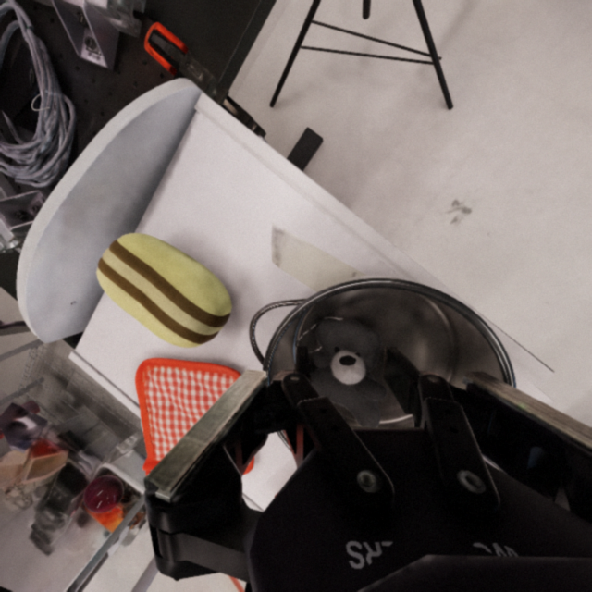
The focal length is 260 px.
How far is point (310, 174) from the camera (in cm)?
93.9
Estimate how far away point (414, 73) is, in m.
0.81
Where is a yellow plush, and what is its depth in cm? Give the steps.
Position in the image: (166, 277)
Edge pixels: (110, 245), (219, 331)
Size in pixels = sqrt((219 - 110)^2 + (331 - 245)^2) = 139 px
Real size ≈ 8.2 cm
Depth = focal length * real size / size in pixels = 260 * 8.2 / 139 = 15.3 cm
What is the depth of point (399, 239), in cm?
92.3
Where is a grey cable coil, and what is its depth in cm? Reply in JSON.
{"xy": [37, 105], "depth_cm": 30.6}
